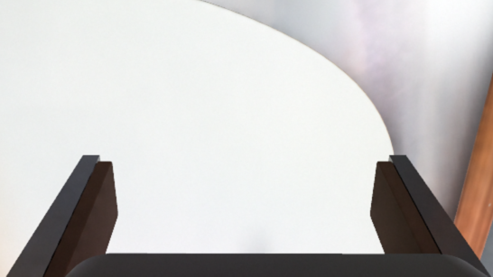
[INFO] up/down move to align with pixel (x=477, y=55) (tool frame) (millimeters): 41 down
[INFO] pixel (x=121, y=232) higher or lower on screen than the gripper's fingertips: lower
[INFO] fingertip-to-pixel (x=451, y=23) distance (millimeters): 250
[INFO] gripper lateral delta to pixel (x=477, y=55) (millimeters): 151 right
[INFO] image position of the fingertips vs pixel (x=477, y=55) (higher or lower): lower
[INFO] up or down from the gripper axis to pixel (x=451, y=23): down
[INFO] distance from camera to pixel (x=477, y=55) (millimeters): 330
